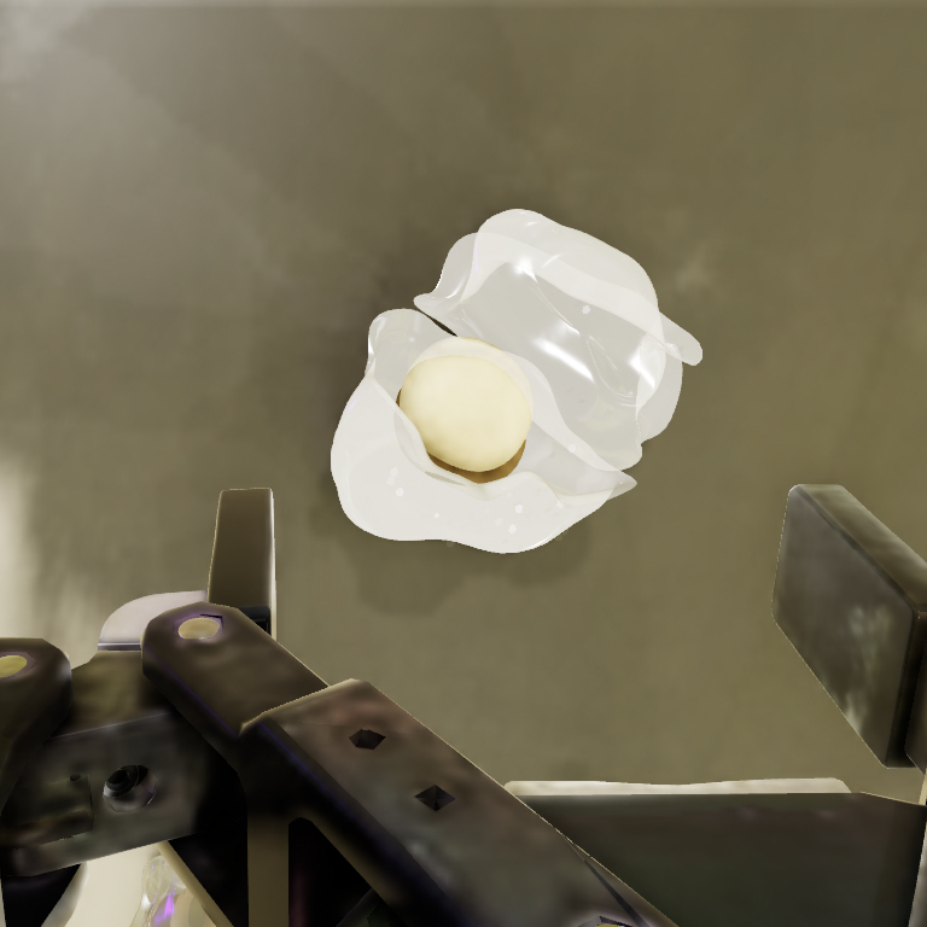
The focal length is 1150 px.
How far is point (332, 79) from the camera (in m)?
0.189
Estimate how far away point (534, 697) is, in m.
0.233
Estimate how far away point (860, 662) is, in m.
0.142
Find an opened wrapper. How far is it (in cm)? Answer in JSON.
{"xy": [605, 305], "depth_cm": 18.8}
